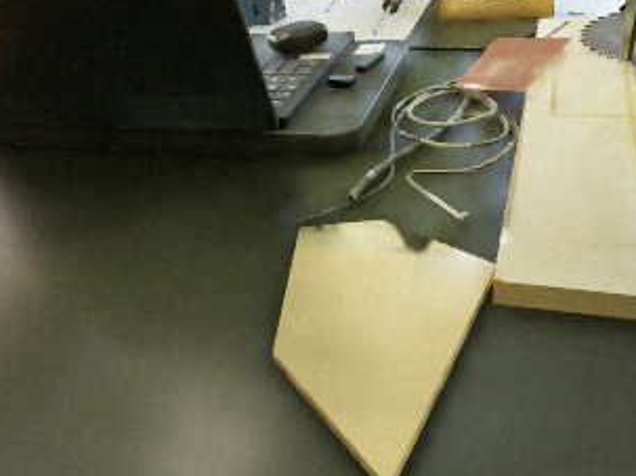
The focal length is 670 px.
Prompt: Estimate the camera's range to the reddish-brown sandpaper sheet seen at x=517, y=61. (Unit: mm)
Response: 636mm

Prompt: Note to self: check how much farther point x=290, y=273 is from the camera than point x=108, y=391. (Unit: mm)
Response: 58mm

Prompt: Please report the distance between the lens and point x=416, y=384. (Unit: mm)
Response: 328mm

